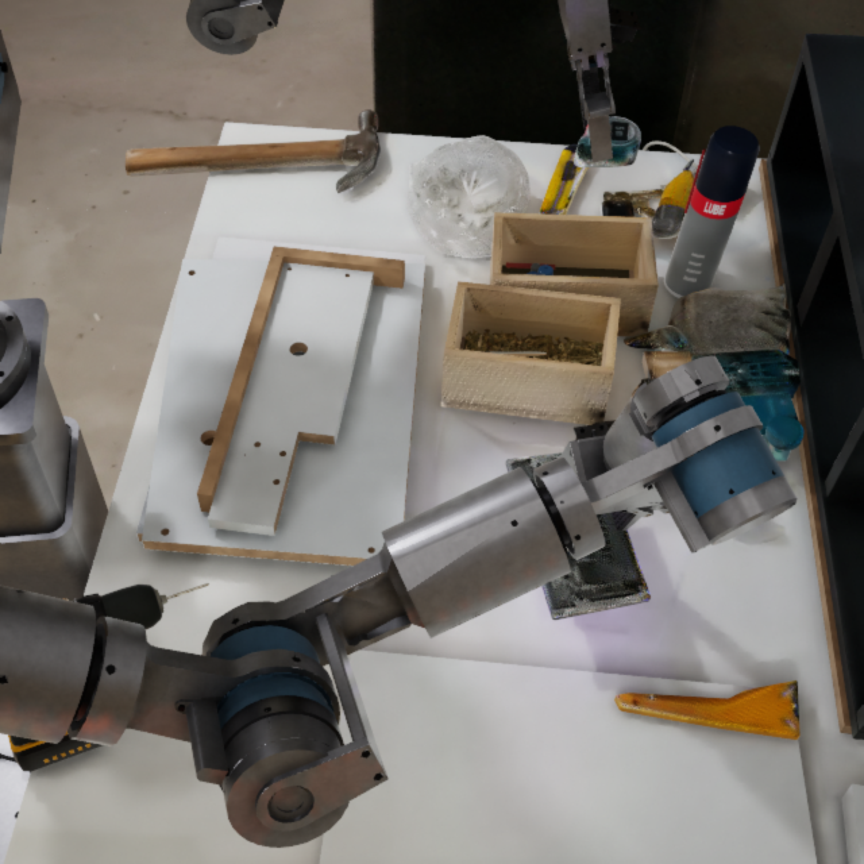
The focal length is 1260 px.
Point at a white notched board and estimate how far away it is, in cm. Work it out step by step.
Position in the image: (292, 389)
Opposite edges: (234, 371), (343, 405)
Size in pixels = √((343 - 234)² + (405 - 371)²) = 114 px
True size ≈ 11.3 cm
Depth = focal length · true size / size in pixels = 1260 · 11.3 / 114 = 124.9 cm
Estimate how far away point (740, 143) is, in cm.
124.7
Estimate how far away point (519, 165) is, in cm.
142.3
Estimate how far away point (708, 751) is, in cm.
105.1
